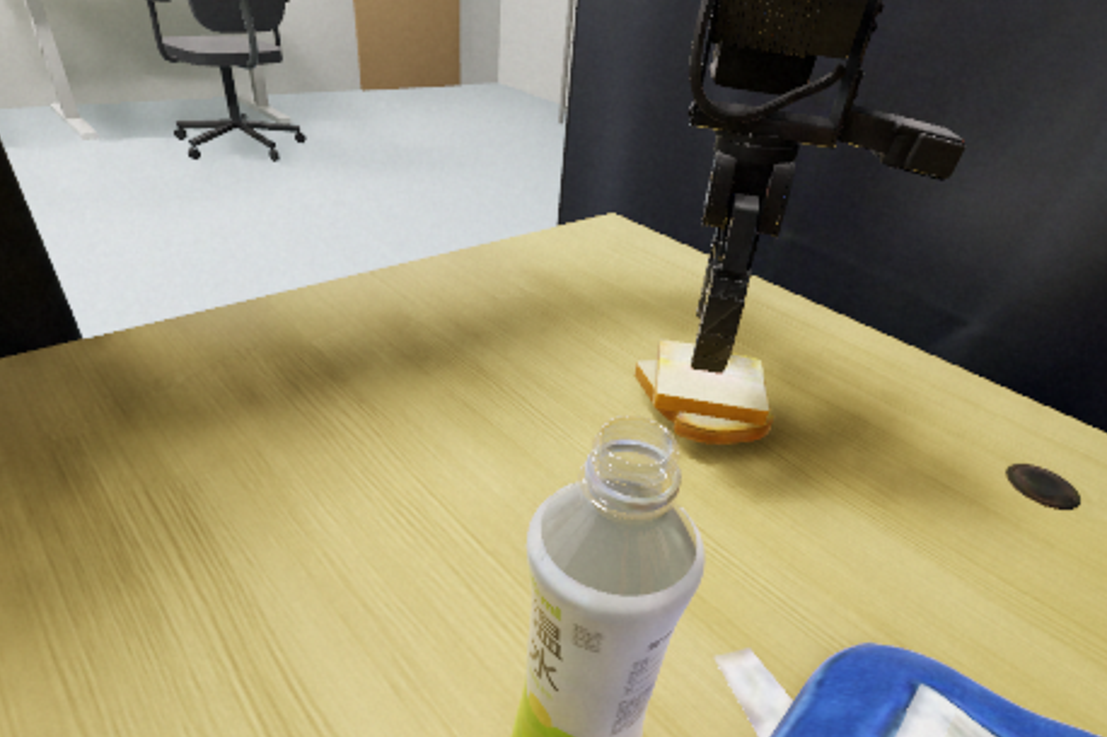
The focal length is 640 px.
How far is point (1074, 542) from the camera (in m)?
0.503
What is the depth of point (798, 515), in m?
0.494
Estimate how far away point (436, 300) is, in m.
0.711
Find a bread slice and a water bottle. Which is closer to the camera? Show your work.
Bread slice: pixel (697, 392), depth ~ 53.6 cm
Water bottle: pixel (644, 566), depth ~ 20.2 cm
Depths: 20.2 < 53.6
Closer: water bottle
